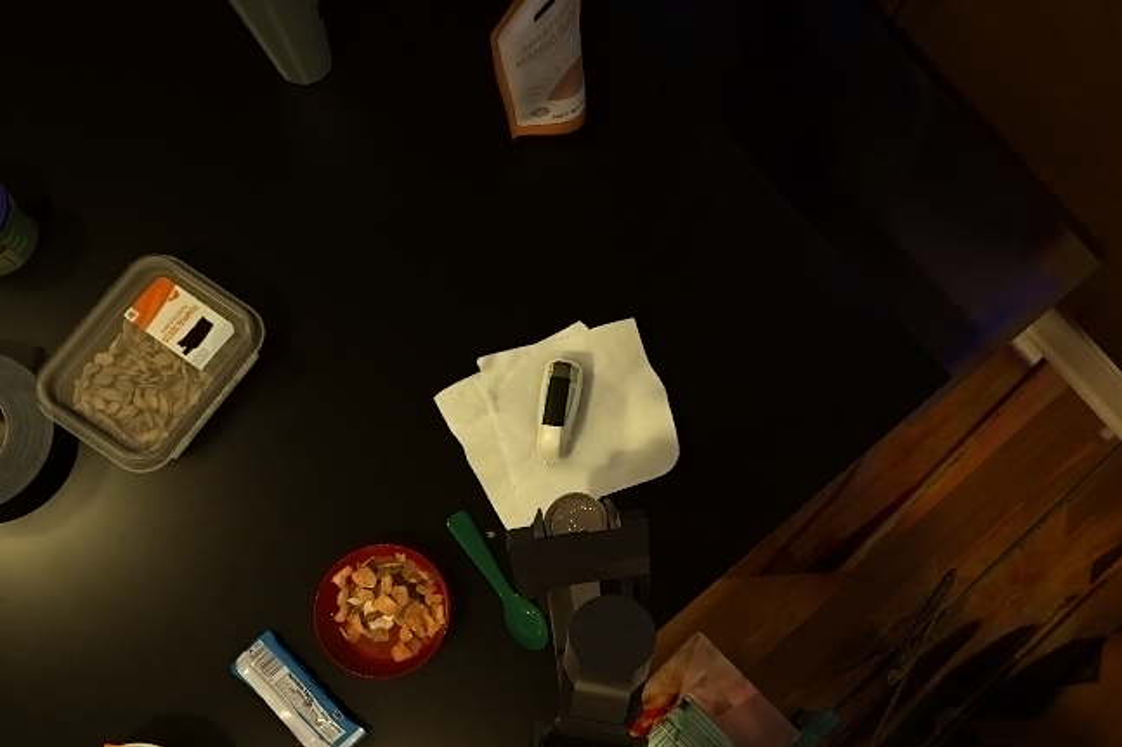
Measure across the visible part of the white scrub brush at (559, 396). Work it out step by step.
Physical size ≈ 10.8 cm
Edge pixels: (550, 462), (565, 357)
Size in the image = sqrt((565 - 550)^2 + (462 - 357)^2) = 106 px
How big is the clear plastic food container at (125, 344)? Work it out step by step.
Physical size ≈ 18.2 cm
Edge pixels: (85, 442), (214, 282)
Size in the image = sqrt((214 - 85)^2 + (442 - 282)^2) = 206 px
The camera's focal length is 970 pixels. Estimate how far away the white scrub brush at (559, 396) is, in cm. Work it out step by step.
Depth = focal length * physical size / size in the image = 970 * 10.8 / 106 = 98.8 cm
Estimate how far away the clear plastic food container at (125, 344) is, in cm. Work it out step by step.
Depth = focal length * physical size / size in the image = 970 * 18.2 / 206 = 85.7 cm
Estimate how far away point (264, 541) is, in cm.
92.7
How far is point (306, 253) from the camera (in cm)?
98.3
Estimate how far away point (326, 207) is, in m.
0.99
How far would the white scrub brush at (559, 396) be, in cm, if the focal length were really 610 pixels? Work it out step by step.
Depth = focal length * physical size / size in the image = 610 * 10.8 / 106 = 62.2 cm
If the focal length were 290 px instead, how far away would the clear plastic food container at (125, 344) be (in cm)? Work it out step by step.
Depth = focal length * physical size / size in the image = 290 * 18.2 / 206 = 25.6 cm
